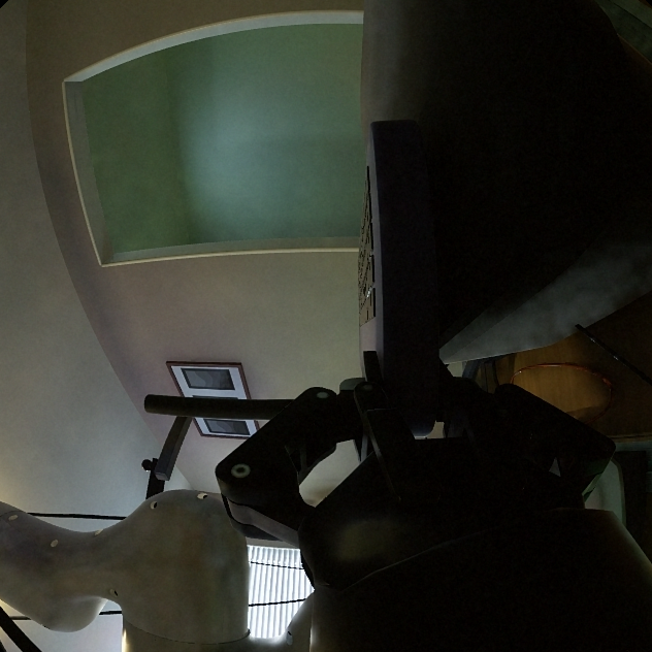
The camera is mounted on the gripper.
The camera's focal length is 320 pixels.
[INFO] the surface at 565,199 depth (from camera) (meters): 0.062
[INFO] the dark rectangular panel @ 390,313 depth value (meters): 0.131
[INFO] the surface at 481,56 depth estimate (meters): 0.080
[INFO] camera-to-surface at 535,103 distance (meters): 0.061
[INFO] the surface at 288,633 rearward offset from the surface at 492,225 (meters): 0.055
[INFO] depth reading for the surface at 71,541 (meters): 0.159
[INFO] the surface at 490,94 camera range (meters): 0.083
